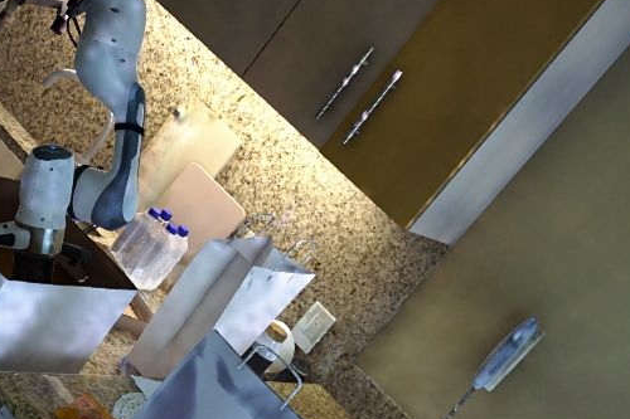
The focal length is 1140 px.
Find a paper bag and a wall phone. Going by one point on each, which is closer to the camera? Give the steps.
Paper bag: at (227, 290), depth ≈ 226.3 cm
Wall phone: at (492, 363), depth ≈ 251.7 cm
Depths: 226.3 < 251.7
Answer: paper bag
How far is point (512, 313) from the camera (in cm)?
259.5
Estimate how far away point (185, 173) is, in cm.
300.7
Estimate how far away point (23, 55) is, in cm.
335.4
